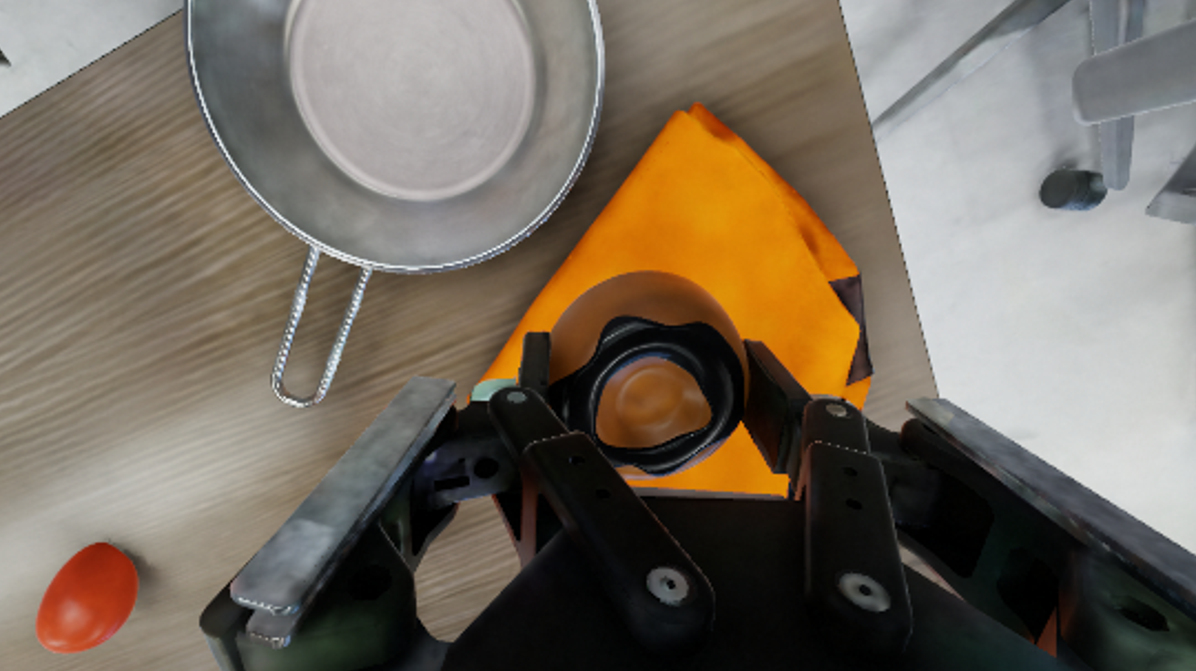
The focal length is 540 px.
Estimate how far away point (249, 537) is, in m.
0.276
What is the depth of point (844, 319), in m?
0.199
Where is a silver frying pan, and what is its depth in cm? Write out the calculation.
Pixel: (384, 87)
Edges: (226, 163), (604, 62)
Size in the image = sqrt((604 - 226)**2 + (163 - 62)**2) = 391 px
Physical size ~ 13.5 cm
Distance from the camera = focal length * physical size / size in the image = 540 * 13.5 / 391 = 18.6 cm
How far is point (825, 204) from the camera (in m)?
0.215
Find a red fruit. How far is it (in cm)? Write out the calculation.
Pixel: (94, 610)
Edges: (56, 573), (116, 633)
Size in the image = sqrt((116 - 56)**2 + (633 - 573)**2) = 85 px
Physical size ~ 4.0 cm
Distance from the camera = focal length * physical size / size in the image = 540 * 4.0 / 85 = 25.4 cm
